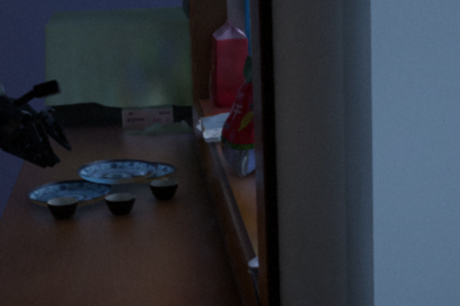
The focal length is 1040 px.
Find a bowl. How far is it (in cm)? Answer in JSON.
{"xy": [67, 206], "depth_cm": 205.1}
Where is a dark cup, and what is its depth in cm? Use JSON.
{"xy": [167, 187], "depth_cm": 216.7}
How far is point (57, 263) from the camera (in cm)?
180.8
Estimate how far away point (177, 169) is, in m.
2.439
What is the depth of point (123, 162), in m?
2.379
